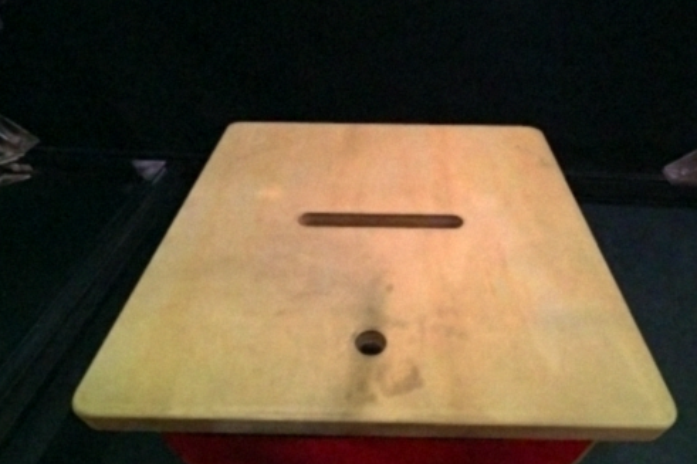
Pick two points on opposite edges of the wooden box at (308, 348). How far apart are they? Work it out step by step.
Physical size ≈ 15.2 cm
Endpoints: (139, 431), (582, 214)
Size in pixels = √((582 - 139)² + (431 - 214)²) = 493 px
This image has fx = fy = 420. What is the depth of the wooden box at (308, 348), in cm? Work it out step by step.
Distance from the camera = focal length × physical size / size in pixels = 420 × 15.2 / 493 = 12.9 cm
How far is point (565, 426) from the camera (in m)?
0.099
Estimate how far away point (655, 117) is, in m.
0.309
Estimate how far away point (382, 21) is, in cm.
27.8
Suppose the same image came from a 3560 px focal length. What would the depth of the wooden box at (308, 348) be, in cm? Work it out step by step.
Distance from the camera = focal length × physical size / size in pixels = 3560 × 15.2 / 493 = 109.8 cm
